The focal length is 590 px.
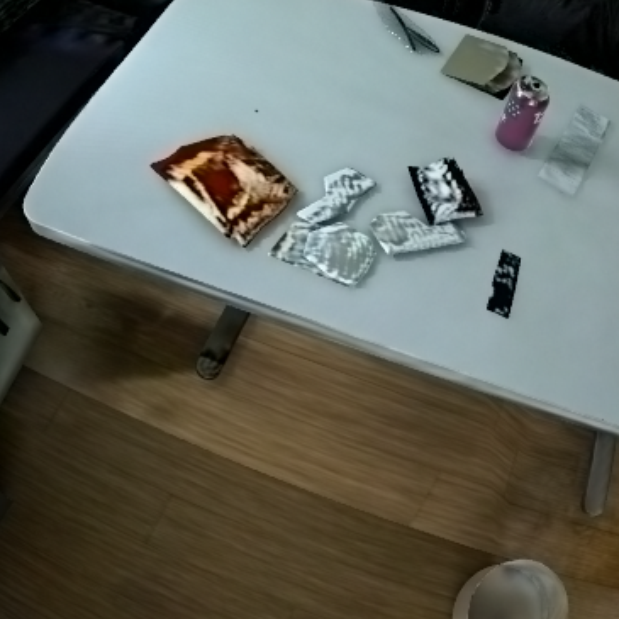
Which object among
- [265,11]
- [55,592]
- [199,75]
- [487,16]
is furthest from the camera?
[487,16]

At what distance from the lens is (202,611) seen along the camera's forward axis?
47.92 inches

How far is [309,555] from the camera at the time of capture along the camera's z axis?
130.1 cm

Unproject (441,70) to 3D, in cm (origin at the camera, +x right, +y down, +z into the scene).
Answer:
(25.3, -43.7, 102.1)

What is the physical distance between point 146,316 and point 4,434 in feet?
1.646

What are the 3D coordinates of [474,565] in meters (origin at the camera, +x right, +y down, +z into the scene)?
(0.406, 0.615, 1.310)

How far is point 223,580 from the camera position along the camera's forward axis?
4.120ft

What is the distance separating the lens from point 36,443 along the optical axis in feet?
4.471

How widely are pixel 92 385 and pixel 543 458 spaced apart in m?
1.188

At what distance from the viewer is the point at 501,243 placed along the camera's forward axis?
844 millimetres

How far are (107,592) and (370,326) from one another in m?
0.945

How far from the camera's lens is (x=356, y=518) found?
1.351m

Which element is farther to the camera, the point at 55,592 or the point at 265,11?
the point at 55,592

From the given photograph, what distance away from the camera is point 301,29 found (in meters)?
1.058

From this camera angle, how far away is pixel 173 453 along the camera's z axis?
1389mm

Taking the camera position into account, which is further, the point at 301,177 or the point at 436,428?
the point at 436,428

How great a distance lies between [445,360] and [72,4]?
4.682 ft
